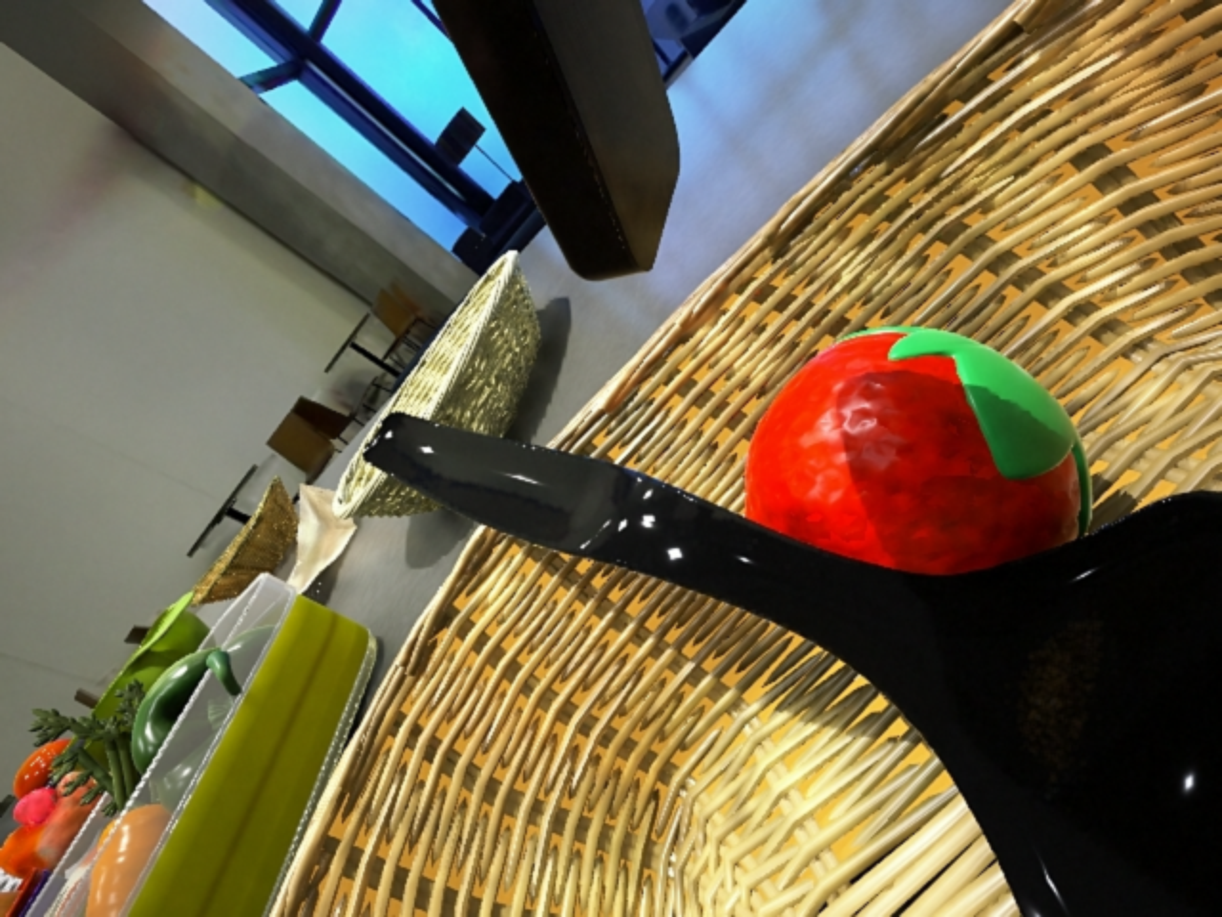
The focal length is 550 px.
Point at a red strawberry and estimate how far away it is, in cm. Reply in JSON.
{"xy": [873, 430], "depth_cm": 6.7}
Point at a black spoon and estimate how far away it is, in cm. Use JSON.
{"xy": [1049, 656], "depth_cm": 6.1}
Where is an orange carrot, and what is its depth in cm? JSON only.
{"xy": [125, 770], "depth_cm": 26.0}
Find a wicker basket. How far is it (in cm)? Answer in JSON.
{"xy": [239, 562], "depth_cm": 78.1}
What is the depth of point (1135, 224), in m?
0.085
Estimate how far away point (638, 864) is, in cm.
10.0
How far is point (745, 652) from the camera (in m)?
0.107
